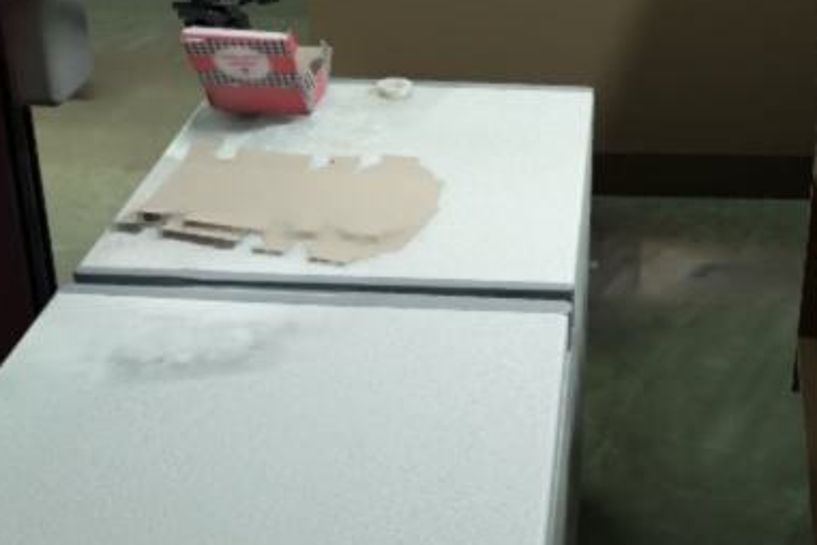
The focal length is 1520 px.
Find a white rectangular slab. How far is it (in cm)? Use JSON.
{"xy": [303, 475], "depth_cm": 167.4}
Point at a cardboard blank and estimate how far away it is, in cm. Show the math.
Location: (264, 179)
Edge pixels: (165, 180), (437, 201)
Size in pixels = √((437 − 165)² + (201 − 180)²) = 273 px
Physical size ≈ 43.8 cm
Depth = focal length × physical size ÷ size in pixels = 1520 × 43.8 ÷ 273 = 243.9 cm
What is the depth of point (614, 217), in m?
4.317
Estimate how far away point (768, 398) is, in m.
3.432
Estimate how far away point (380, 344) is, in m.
1.934
